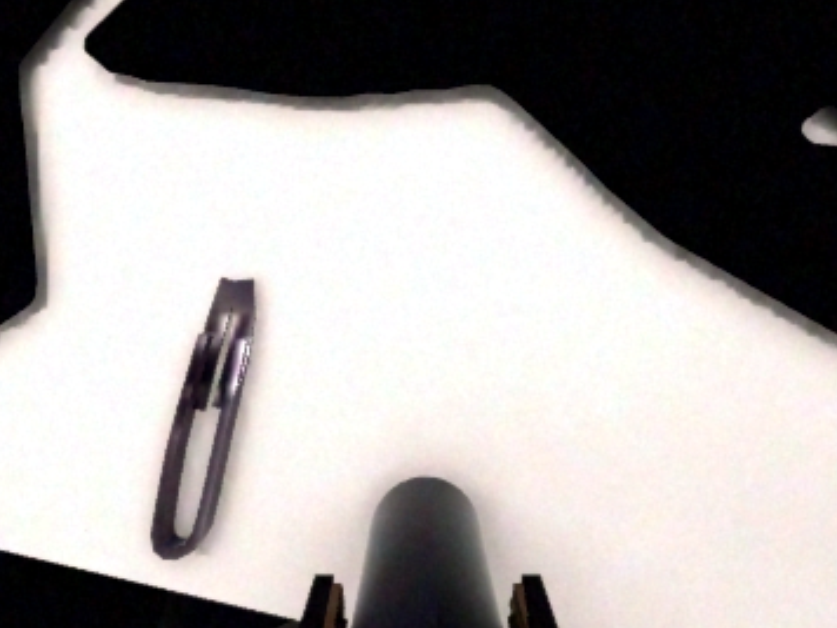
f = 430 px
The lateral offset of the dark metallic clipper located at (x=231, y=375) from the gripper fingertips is 79 millimeters left.
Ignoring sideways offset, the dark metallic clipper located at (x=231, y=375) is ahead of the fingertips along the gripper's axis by 86 millimeters.
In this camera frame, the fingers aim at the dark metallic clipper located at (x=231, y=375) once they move up.
